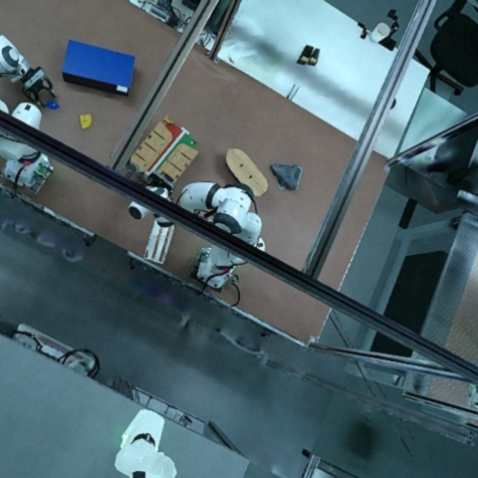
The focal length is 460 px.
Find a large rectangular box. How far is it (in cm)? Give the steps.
Pixel: (79, 58)
Edge pixels: (64, 60), (132, 76)
Size in the image = √((132 - 64)² + (76 - 60)²) = 70 px
Real size ≈ 33.1 cm
Distance from the camera = focal length × real size / size in the image = 460 × 33.1 / 70 = 217.5 cm
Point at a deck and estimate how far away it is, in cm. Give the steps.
Pixel: (262, 186)
Edge pixels: (228, 149), (263, 193)
Size in the image = √((263 - 228)² + (193 - 149)²) = 56 px
Real size ≈ 29.3 cm
Distance from the camera = focal length × real size / size in the image = 460 × 29.3 / 56 = 240.7 cm
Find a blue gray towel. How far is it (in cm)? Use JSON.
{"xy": [286, 176], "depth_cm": 251.8}
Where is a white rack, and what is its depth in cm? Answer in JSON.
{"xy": [154, 251], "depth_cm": 221.4}
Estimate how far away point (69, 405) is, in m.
2.159
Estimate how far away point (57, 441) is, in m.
2.127
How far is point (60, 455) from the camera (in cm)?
212.2
